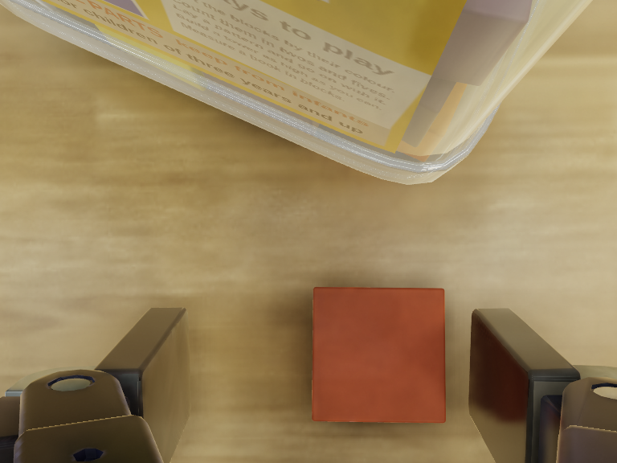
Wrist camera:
I need the width of the red block at x=382, y=355. [inches] A rough figure will do. 1 inch
What's the z-distance of the red block at x=382, y=355 from the camera? [inches] A rough figure will do. 5 inches
